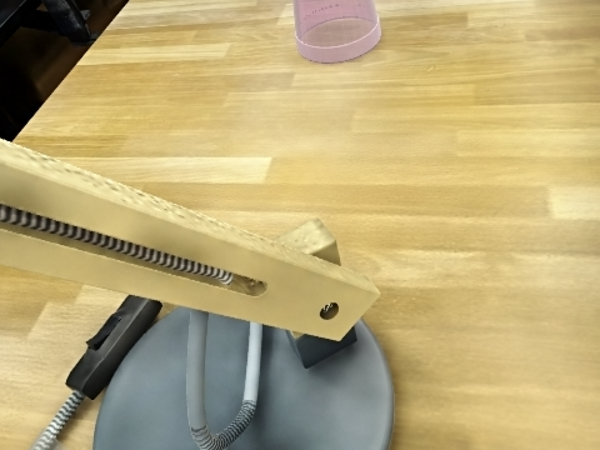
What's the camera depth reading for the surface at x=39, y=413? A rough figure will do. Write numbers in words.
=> Thirty-one centimetres.
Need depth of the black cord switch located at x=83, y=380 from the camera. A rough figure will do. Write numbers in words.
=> Thirty centimetres.
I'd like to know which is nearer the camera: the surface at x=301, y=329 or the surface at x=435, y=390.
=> The surface at x=301, y=329.
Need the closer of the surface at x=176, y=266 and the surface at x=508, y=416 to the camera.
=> The surface at x=176, y=266.
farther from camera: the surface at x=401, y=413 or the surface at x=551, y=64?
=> The surface at x=551, y=64.
